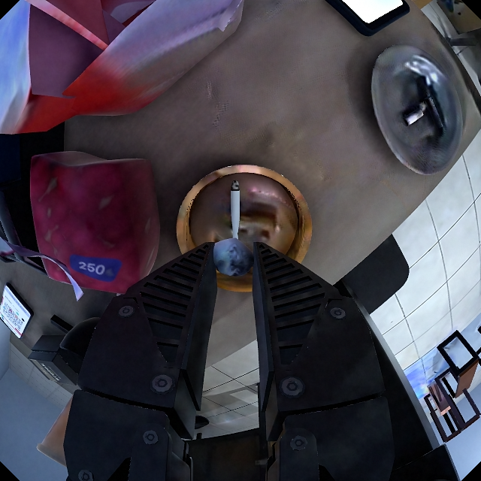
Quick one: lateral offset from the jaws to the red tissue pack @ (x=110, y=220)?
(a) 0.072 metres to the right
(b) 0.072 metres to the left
(b)

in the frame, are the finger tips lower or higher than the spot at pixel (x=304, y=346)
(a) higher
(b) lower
(a)

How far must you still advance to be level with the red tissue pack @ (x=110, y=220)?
0.020 metres

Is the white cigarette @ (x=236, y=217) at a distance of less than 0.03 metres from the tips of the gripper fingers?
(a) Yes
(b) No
(b)

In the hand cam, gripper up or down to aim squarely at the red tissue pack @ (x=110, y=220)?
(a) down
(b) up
(b)

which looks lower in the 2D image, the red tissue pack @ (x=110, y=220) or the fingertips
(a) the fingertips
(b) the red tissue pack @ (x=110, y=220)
(a)

